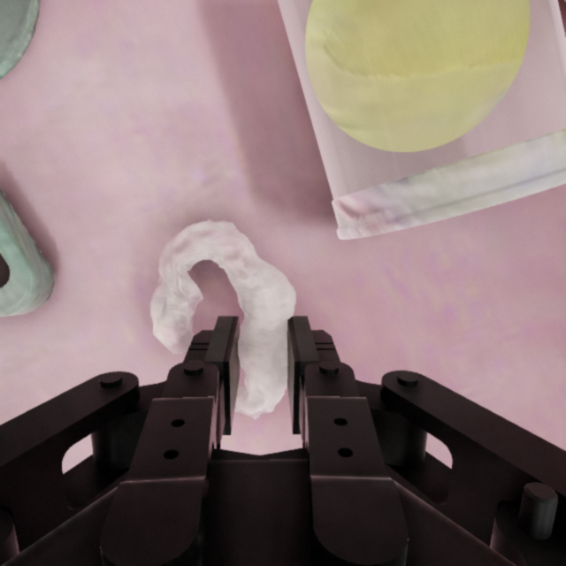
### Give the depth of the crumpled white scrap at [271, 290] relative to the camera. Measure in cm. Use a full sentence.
The crumpled white scrap at [271, 290] sits 14.9 centimeters from the camera.

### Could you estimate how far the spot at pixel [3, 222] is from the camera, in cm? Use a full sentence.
The distance from the camera to the spot at pixel [3, 222] is 17.0 centimeters.

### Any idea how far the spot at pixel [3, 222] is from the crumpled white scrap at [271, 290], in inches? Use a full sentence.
The spot at pixel [3, 222] and the crumpled white scrap at [271, 290] sit about 4.0 inches from each other.

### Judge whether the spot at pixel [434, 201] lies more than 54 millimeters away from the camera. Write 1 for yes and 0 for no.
1

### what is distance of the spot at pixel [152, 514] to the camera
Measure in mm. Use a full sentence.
The depth of the spot at pixel [152, 514] is 62 millimeters.

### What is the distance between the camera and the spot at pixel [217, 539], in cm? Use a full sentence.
The spot at pixel [217, 539] appears at a camera distance of 6.9 centimeters.

